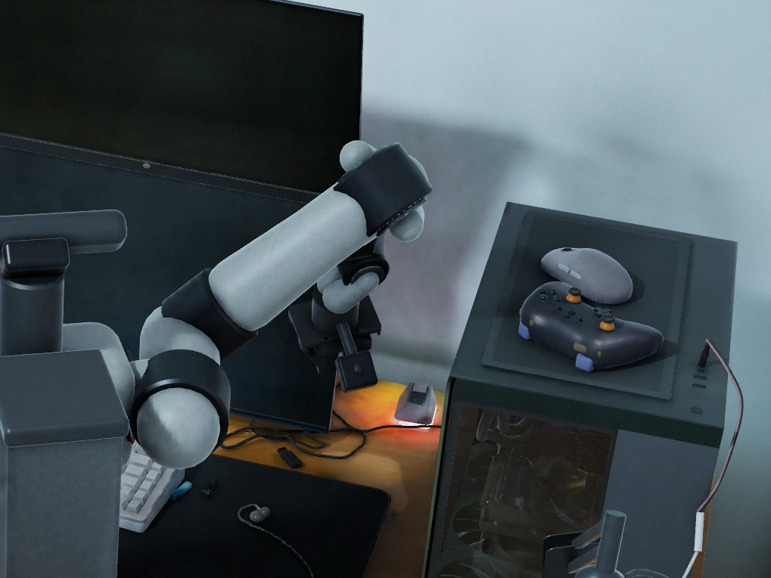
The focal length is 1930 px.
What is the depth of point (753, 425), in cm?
266.7
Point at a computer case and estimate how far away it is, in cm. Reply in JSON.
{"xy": [655, 457], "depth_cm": 198.7}
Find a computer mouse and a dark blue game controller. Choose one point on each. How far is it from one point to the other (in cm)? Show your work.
Computer mouse: at (582, 266), depth ≈ 216.7 cm
Dark blue game controller: at (622, 343), depth ≈ 201.4 cm
Difference in the image plane ≈ 8.5 cm
Depth difference = 216.7 − 201.4 = 15.3 cm
Distance = √(difference in the image plane² + depth difference²) = √(8.5² + 15.3²) = 17.5 cm
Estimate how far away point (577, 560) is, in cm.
167.6
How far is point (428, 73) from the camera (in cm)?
255.5
